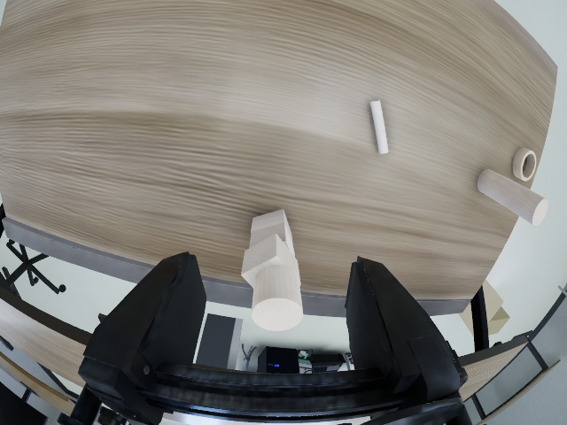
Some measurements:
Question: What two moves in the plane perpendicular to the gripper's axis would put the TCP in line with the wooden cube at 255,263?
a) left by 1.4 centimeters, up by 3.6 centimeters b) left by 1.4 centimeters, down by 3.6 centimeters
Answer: b) left by 1.4 centimeters, down by 3.6 centimeters

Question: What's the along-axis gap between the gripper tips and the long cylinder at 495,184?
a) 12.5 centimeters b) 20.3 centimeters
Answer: a) 12.5 centimeters

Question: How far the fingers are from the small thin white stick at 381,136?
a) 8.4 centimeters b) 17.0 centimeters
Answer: b) 17.0 centimeters

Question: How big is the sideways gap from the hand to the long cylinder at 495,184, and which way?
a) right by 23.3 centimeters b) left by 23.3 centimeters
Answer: a) right by 23.3 centimeters

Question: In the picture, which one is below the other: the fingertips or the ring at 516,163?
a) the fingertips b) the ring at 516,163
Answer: a) the fingertips

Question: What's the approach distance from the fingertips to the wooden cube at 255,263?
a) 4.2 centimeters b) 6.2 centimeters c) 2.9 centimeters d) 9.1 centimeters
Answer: b) 6.2 centimeters

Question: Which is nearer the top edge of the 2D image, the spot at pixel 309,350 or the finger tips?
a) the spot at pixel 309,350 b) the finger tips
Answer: b) the finger tips

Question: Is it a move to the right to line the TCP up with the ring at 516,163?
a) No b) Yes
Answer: b) Yes

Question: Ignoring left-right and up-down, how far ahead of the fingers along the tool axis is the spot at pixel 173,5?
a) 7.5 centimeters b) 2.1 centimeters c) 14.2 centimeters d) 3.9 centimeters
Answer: c) 14.2 centimeters

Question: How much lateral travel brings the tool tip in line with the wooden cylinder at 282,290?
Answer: Right by 0.3 centimeters

